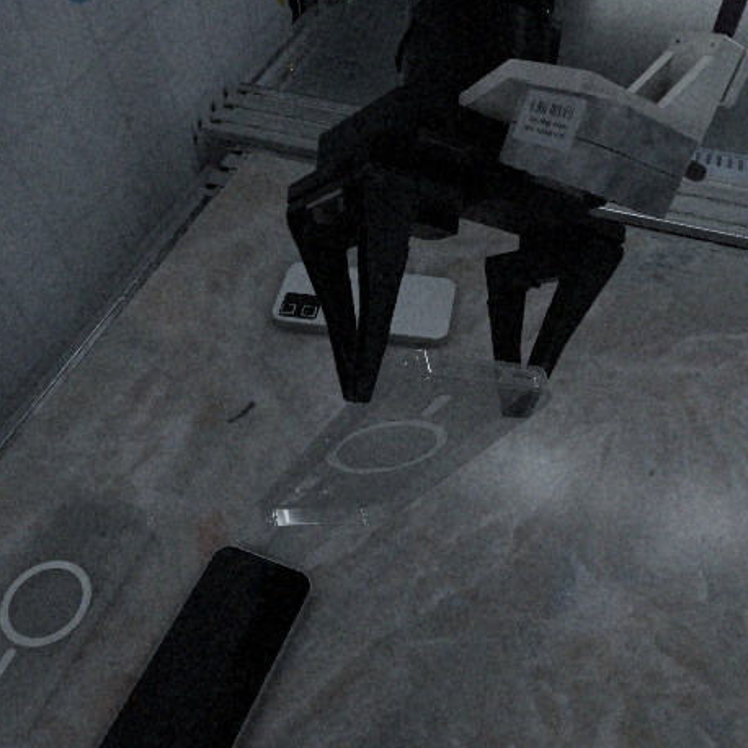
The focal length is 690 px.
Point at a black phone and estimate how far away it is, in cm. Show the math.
Pixel: (242, 649)
Edges: (153, 652), (257, 704)
Apparent size = √((257 - 153)² + (704 - 652)²) = 116 px
Real size ≈ 7.1 cm
Distance from the camera = focal length × real size / apparent size = 690 × 7.1 / 116 = 42.2 cm
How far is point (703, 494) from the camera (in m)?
0.479
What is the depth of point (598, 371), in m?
0.542
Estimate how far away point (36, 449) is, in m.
0.505
